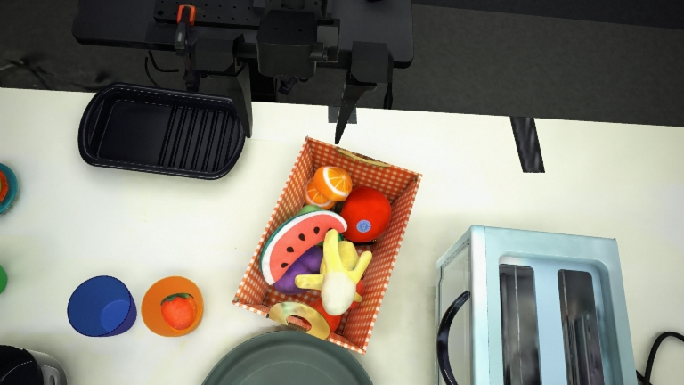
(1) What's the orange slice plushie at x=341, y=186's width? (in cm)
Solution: 5.9 cm
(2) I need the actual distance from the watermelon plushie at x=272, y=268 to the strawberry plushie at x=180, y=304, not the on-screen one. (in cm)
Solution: 13.8 cm
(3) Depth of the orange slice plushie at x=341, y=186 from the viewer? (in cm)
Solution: 74.1 cm
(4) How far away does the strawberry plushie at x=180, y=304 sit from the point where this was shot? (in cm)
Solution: 68.8 cm
